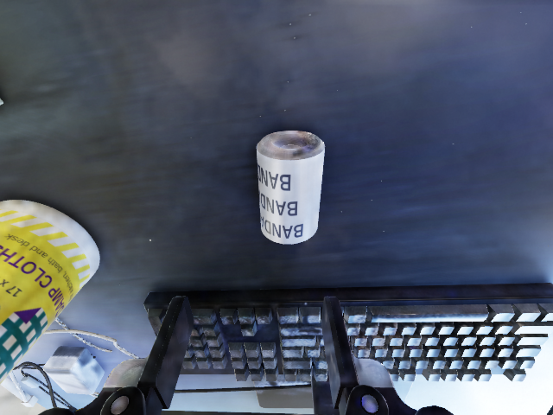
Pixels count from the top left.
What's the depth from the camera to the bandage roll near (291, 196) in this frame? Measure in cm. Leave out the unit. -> 17
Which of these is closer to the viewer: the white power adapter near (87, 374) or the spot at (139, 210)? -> spot at (139, 210)
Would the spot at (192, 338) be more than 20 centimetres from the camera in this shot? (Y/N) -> Y
